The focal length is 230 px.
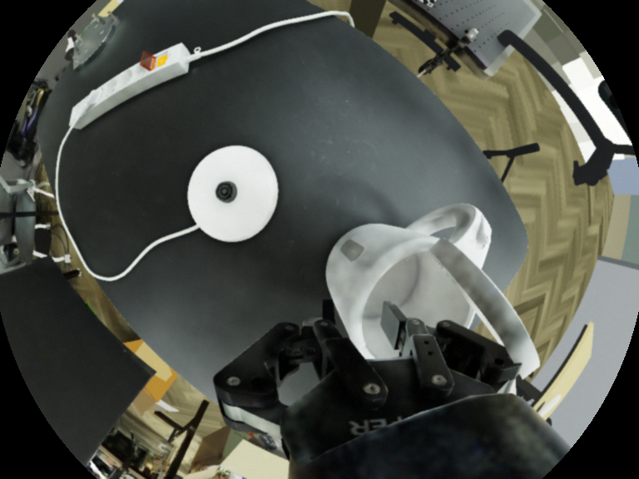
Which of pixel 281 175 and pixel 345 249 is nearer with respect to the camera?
pixel 345 249

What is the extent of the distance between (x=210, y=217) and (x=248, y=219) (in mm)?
57

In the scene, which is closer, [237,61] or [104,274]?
[237,61]

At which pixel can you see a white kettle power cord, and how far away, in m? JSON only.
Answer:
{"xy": [192, 229], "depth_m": 0.293}

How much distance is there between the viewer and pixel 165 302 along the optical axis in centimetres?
31.1

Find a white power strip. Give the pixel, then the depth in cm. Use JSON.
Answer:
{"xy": [146, 74], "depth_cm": 22.4}

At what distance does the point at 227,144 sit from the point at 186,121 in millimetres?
90

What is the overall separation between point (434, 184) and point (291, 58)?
29.9 centimetres

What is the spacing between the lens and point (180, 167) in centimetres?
28.7

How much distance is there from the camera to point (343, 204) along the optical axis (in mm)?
305

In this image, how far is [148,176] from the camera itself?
28.5 centimetres

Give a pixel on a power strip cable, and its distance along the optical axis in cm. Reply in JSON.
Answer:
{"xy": [202, 54], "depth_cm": 24.4}

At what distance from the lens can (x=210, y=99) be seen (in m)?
0.28

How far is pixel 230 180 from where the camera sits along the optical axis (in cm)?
27.8

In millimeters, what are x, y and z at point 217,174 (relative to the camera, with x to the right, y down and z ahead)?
(-139, -89, 277)

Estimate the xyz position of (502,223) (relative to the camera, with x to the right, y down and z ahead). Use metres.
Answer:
(0.336, -0.030, 0.319)

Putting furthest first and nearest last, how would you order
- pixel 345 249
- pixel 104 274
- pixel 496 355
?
pixel 104 274 → pixel 345 249 → pixel 496 355

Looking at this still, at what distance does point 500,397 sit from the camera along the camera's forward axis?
0.03 metres

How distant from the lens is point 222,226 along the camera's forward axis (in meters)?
0.28

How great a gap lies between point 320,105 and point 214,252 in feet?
0.87
